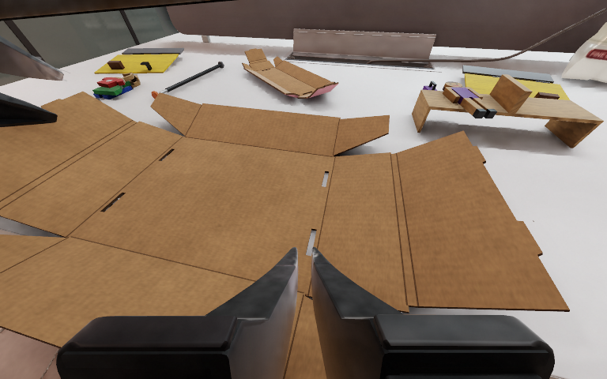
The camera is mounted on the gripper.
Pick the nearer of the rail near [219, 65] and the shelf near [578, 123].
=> shelf
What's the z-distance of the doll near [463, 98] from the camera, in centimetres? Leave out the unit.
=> 26.1
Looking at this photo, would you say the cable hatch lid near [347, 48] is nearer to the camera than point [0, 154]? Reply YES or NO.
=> NO
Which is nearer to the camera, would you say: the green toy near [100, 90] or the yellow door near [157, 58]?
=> green toy
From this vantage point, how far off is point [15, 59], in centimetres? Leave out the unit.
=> 19.1
